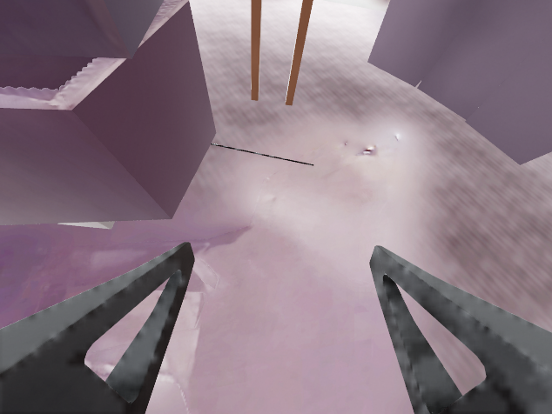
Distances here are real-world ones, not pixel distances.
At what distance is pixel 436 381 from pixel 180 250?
0.388 ft

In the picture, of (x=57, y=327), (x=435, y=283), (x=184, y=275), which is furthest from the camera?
(x=184, y=275)

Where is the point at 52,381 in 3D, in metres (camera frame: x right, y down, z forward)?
(-0.052, 0.041, 0.046)

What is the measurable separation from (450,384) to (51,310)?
13.4 cm

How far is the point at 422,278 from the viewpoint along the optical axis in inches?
2.85

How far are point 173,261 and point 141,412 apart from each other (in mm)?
56

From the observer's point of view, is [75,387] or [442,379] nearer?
[75,387]

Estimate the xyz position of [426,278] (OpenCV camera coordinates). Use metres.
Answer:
(0.054, 0.027, 0.072)

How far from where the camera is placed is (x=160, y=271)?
83mm

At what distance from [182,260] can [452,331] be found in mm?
108

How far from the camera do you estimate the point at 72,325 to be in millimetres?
50

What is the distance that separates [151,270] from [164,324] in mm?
29

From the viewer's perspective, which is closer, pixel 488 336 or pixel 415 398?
pixel 488 336

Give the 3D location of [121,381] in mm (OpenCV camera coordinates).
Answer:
(-59, 68, 75)

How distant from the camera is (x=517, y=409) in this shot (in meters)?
0.04

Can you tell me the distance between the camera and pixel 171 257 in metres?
0.09

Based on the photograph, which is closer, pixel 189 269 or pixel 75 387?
pixel 75 387

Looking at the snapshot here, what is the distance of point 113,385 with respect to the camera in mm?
75

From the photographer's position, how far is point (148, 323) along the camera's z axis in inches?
3.44

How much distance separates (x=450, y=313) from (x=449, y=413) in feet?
0.10

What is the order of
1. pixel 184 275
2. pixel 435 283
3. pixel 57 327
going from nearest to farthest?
pixel 57 327
pixel 435 283
pixel 184 275

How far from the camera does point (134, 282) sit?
6.9 centimetres

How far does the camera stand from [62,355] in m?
0.05
